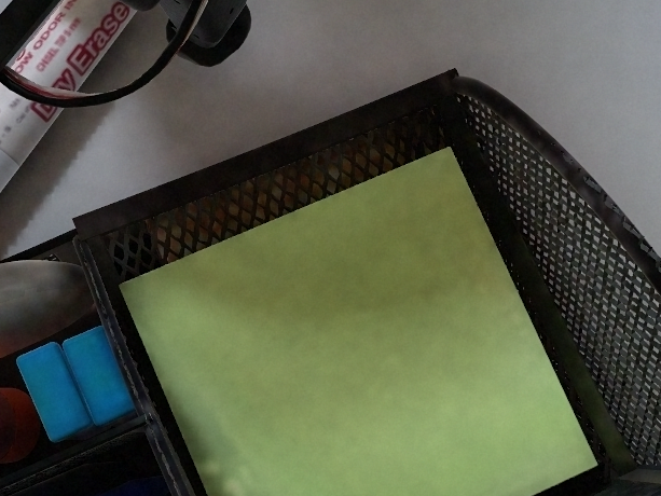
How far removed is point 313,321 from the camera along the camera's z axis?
0.279 meters

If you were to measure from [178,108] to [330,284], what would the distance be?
3.43 inches

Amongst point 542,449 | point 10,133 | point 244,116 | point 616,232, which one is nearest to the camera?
point 616,232

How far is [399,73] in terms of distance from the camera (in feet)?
1.157

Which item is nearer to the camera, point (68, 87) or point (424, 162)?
point (424, 162)

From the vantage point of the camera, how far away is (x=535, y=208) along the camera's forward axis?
0.956 ft

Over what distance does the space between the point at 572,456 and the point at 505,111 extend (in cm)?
7.2

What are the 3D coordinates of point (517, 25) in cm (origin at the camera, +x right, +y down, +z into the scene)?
(4.9, -5.8, 35.7)

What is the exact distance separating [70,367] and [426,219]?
0.079m

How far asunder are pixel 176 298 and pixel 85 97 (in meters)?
0.062

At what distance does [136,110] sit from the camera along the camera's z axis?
0.345 m

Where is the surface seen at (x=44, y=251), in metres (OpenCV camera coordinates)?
(-0.061, 0.001, 0.292)

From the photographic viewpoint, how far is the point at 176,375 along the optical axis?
0.274 metres

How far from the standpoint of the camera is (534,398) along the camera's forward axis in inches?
11.02

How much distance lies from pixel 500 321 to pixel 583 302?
0.78 inches

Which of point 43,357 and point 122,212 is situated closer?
point 43,357

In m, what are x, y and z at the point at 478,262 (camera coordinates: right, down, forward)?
(0.031, 0.003, 0.284)

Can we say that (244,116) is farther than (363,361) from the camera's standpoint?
Yes

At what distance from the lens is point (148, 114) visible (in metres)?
0.345

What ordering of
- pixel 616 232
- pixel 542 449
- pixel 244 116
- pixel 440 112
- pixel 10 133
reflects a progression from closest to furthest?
pixel 616 232 → pixel 542 449 → pixel 440 112 → pixel 10 133 → pixel 244 116

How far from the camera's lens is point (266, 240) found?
280mm

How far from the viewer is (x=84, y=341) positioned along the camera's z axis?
10.36 inches

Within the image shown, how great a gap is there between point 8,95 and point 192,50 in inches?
2.01
